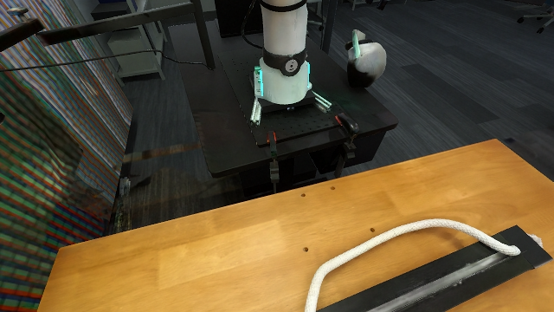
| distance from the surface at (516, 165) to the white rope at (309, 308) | 27.7 in |
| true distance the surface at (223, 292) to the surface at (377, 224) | 14.2 in |
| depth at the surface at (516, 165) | 24.0 in |
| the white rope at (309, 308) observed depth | 13.5 in |
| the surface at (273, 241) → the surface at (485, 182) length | 22.6 in |
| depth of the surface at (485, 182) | 22.7 in |
